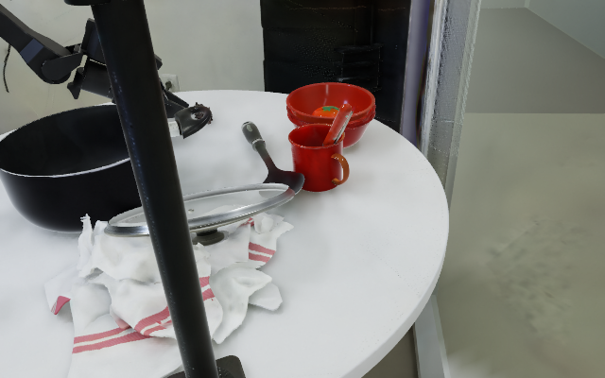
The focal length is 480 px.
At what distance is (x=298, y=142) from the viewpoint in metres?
0.783

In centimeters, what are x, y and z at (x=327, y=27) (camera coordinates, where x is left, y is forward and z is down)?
(-6.1, 117.8, -39.5)

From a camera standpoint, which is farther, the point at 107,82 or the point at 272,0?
the point at 272,0

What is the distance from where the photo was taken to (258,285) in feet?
1.798

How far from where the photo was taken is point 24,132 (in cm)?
75.9

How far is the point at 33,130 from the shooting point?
2.537 feet

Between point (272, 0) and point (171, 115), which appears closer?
point (171, 115)

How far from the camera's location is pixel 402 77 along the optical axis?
1234 millimetres

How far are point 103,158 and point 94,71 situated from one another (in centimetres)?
16.1

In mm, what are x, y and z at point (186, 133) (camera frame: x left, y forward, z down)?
(176, 733, -84)

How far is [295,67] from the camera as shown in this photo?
1239 millimetres

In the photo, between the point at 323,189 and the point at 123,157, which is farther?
the point at 123,157

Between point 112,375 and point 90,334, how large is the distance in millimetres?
69

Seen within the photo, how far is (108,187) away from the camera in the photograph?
0.645 metres

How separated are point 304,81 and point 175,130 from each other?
577mm

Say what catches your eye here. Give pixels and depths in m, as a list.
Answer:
- black ladle [291,176]: 0.764 m
- red handled utensil [332,133]: 0.696 m
- red mug [317,166]: 0.730 m
- glass pot lid [224,210]: 0.694 m

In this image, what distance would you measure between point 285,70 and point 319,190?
0.586m

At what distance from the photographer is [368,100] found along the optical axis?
0.889 meters
